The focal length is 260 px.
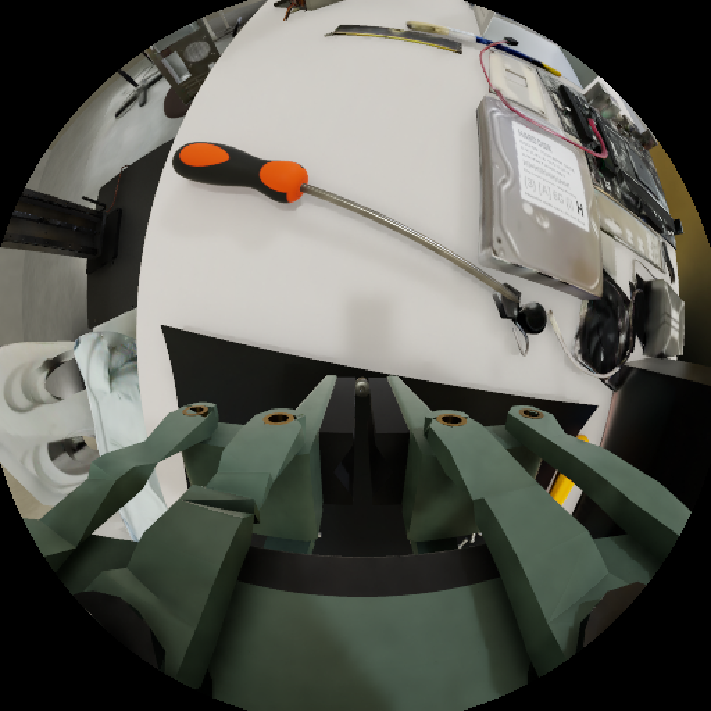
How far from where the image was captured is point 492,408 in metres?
0.132

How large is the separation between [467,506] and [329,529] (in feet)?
0.545

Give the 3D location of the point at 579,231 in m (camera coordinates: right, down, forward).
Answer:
(0.155, -0.086, 0.113)

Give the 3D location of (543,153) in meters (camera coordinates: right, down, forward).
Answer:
(0.135, -0.145, 0.106)

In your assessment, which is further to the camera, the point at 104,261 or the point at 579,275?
the point at 104,261

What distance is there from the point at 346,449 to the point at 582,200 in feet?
0.730

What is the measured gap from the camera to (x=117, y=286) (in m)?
0.485

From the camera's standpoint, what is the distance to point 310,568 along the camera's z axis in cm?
1.9

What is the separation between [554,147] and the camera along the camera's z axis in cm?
10.4

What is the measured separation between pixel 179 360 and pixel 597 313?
309 millimetres

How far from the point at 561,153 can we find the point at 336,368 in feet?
0.764

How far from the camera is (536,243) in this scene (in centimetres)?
11.7

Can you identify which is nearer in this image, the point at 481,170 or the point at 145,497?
the point at 481,170

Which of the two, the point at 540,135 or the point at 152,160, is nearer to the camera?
the point at 540,135

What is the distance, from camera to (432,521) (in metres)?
0.044

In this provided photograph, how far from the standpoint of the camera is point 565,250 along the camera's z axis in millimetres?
116

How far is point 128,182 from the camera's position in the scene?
44.1 centimetres
